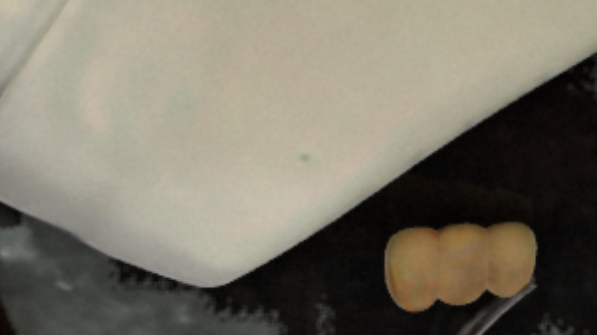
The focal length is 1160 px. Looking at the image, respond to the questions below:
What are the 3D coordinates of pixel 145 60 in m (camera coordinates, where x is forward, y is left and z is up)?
(0.129, 0.017, 0.012)

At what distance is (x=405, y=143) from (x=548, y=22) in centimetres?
2.3

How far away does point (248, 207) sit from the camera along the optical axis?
0.462 ft

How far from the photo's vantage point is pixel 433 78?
0.409ft

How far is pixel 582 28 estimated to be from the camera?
116 millimetres

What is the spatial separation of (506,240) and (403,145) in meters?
0.024

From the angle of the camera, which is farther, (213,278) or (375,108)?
(213,278)

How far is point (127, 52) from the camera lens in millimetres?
129

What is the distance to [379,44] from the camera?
123 millimetres

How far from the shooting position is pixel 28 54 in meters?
0.136

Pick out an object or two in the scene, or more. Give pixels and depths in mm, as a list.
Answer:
- tan dental crown (457, 256): 146 mm

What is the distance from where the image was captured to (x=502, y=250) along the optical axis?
147mm

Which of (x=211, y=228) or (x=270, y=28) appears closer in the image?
(x=270, y=28)

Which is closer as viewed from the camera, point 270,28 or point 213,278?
point 270,28

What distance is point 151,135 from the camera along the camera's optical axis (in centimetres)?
13.5

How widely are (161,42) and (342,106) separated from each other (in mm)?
21

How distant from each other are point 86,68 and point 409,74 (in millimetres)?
36

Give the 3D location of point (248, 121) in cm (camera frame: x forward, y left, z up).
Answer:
(13.2, 0.6, 0.5)
